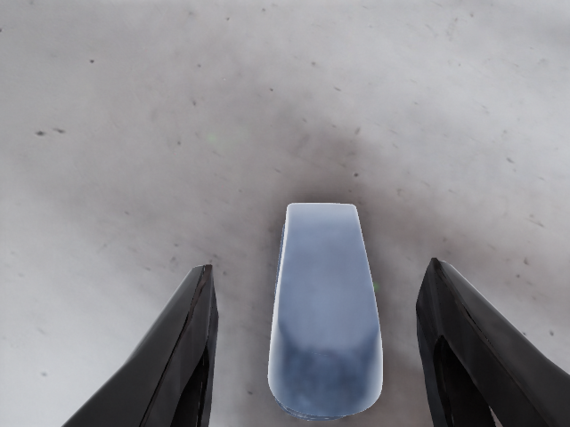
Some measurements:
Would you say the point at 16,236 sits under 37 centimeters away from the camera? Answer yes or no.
Yes
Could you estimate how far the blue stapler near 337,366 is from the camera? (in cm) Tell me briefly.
About 9 centimeters.
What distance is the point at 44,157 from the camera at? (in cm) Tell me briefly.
Looks like 16 centimeters.
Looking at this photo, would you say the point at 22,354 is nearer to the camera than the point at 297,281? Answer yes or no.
No
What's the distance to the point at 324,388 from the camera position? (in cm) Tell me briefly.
Close to 9 centimeters.
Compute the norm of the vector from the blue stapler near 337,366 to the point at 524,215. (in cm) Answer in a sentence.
That's roughly 9 centimeters.
